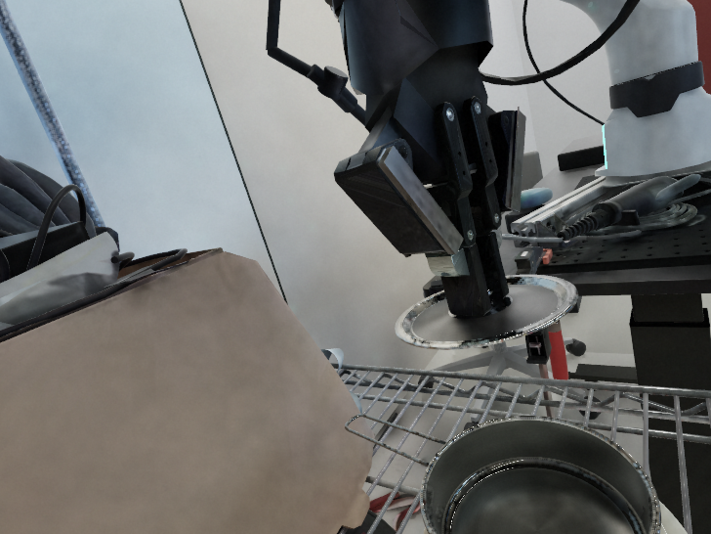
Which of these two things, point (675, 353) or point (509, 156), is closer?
point (509, 156)

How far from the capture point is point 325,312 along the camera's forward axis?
1346mm

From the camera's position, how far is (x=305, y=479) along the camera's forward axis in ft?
1.04

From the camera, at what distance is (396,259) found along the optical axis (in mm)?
1720

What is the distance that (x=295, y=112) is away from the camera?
130.5cm

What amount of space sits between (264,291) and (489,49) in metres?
0.25

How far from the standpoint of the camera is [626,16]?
225mm

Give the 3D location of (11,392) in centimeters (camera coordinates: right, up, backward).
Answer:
(-17.8, -6.5, -21.9)

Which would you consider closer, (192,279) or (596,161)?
(192,279)

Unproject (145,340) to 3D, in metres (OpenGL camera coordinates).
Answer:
(-0.138, -0.048, -0.276)

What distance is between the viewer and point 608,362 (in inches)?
60.24

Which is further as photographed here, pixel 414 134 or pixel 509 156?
pixel 509 156

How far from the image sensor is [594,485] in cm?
21.1

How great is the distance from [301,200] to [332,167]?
21.2 centimetres

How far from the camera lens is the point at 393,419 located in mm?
1560

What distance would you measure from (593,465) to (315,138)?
1297 mm

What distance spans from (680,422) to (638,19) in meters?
0.56
